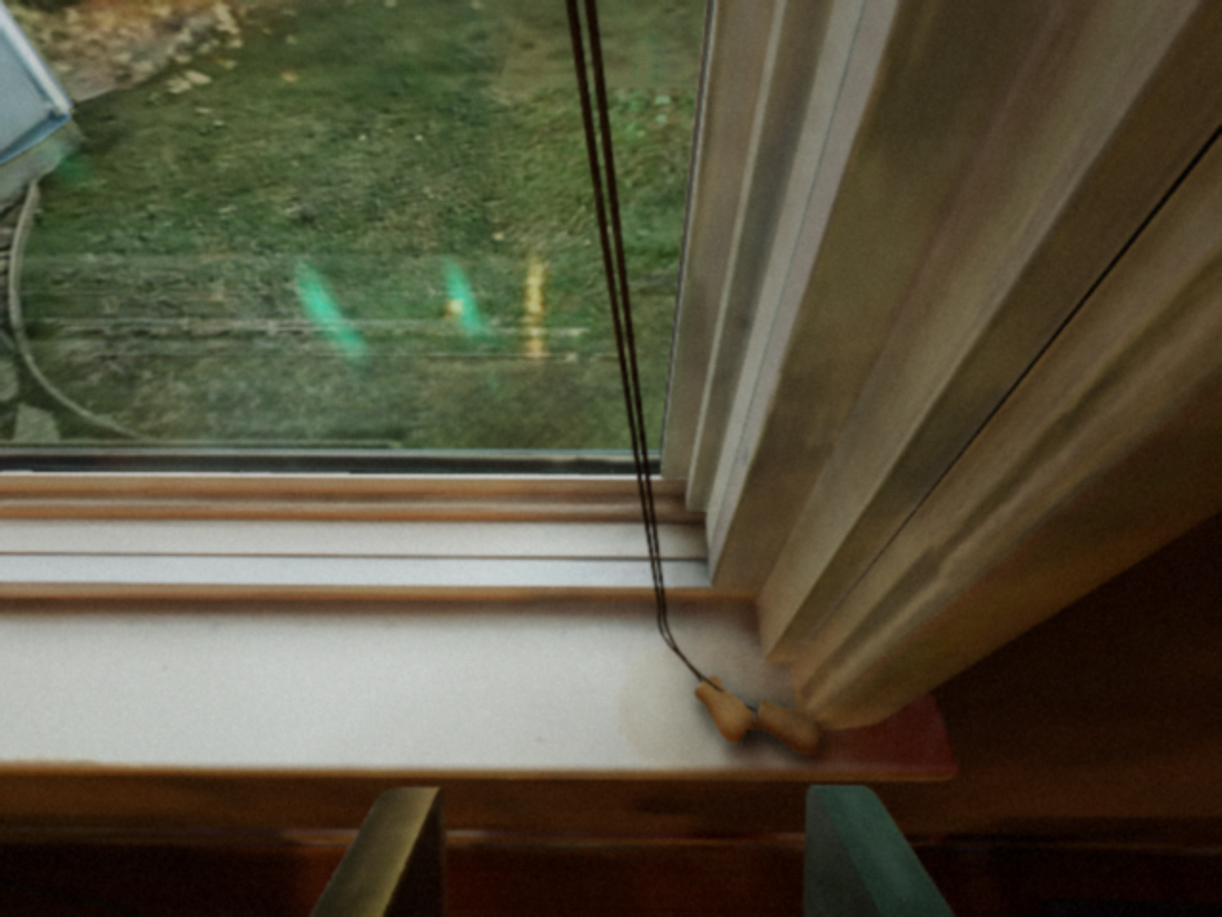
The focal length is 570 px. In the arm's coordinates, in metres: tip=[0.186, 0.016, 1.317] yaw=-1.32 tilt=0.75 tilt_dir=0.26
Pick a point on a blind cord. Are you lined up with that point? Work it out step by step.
Blind cord: pixel (778, 725)
Where the gripper would land, going straight down: (614, 887)
Error right in the picture ≈ 0.082 m
Error up in the picture ≈ 0.062 m
Picture right, in the arm's axes = (cos(yaw), sin(yaw)) = (cos(-1.32), sin(-1.32)) = (0.248, -0.969)
Picture up, in the arm's axes = (-sin(yaw), cos(yaw)) = (0.969, 0.248)
Move = error right × picture right + error up × picture up = 0.082 × (0.248, -0.969) + 0.062 × (0.969, 0.248) = (0.080, -0.064) m
Goal = tip + move = (0.186, 0.016) + (0.080, -0.064) = (0.266, -0.048) m
Distance to move = √(0.080² + (-0.064)²) = 0.102 m
Lined up (within 0.02 m)? 0.102 ≥ 0.02, so no
